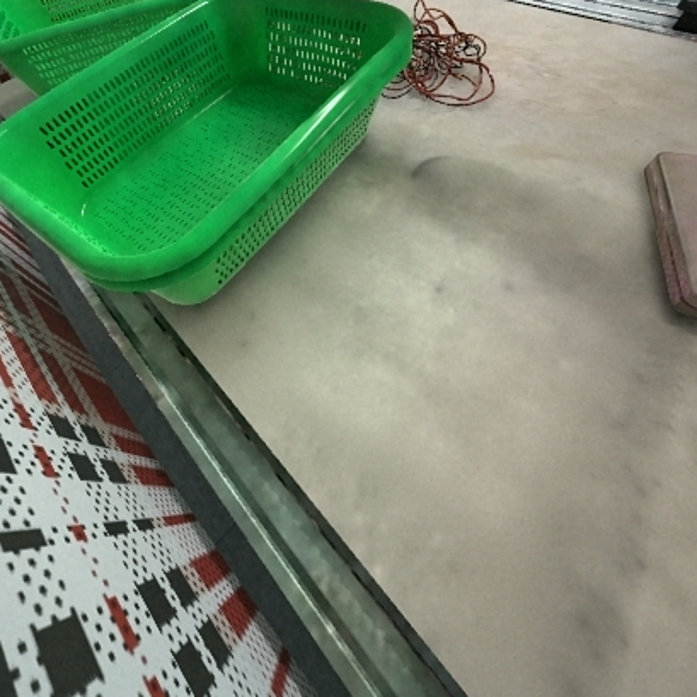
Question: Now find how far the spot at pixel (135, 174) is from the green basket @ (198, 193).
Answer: around 4 inches

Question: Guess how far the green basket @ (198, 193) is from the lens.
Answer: around 12 inches

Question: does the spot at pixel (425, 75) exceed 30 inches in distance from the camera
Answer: no

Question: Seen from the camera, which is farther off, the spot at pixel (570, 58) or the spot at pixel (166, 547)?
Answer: the spot at pixel (570, 58)

